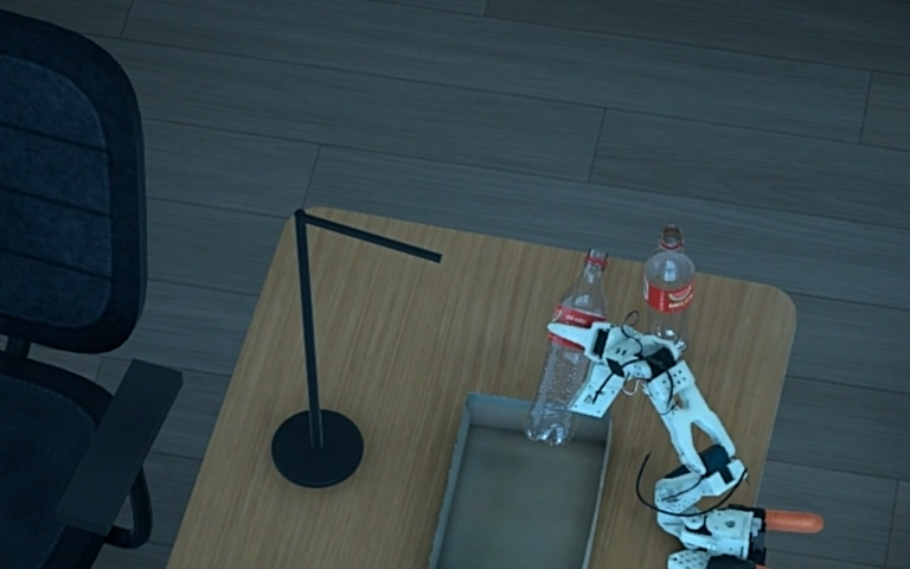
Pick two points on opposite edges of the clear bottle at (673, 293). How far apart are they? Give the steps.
True size ≈ 6.5 cm
Endpoints: (643, 292), (694, 294)
Size in pixels = sqrt((694 - 643)^2 + (294 - 292)^2) = 51 px
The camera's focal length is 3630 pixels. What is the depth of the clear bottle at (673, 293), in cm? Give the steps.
Distance = focal length * true size / size in pixels = 3630 * 6.5 / 51 = 462.6 cm
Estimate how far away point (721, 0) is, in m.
6.14
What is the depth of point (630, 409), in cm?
469.2
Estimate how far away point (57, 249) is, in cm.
485.4
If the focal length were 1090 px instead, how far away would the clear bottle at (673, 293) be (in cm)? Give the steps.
Distance = focal length * true size / size in pixels = 1090 * 6.5 / 51 = 138.9 cm
